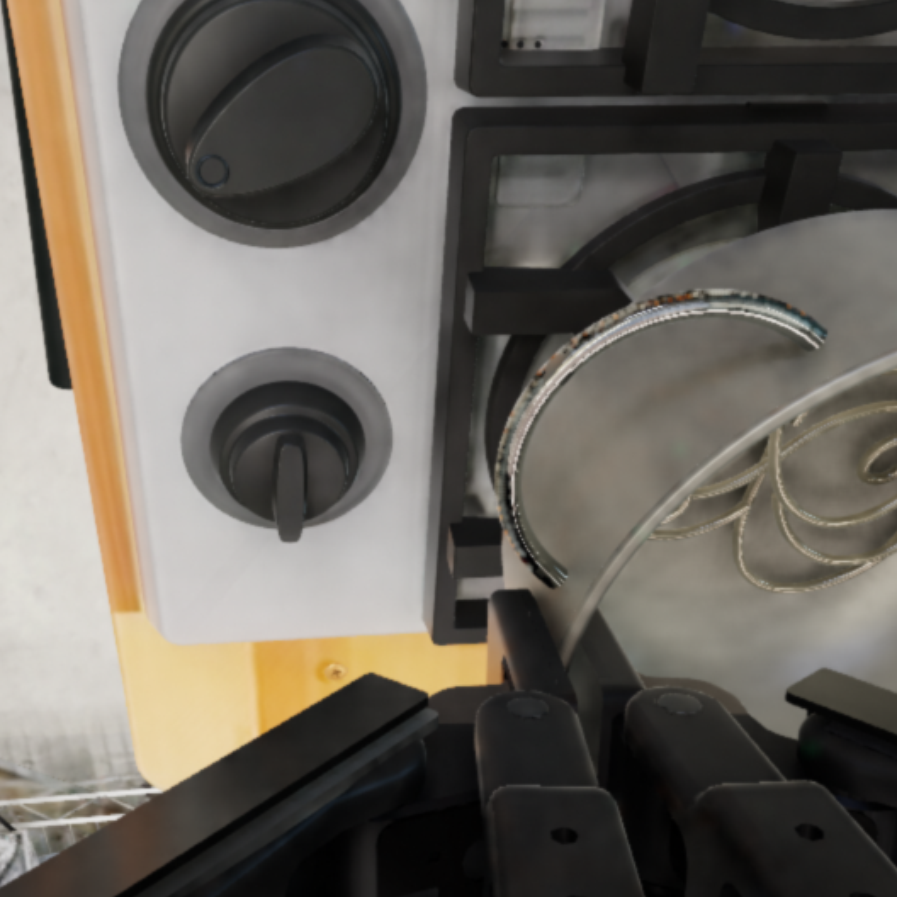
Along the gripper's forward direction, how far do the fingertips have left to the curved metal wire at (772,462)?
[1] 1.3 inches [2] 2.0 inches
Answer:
1
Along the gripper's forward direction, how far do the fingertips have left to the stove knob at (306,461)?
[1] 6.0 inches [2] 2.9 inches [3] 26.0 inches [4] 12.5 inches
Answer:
2
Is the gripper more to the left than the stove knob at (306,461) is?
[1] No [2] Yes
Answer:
1
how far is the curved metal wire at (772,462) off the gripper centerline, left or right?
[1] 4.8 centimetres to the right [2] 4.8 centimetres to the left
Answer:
1
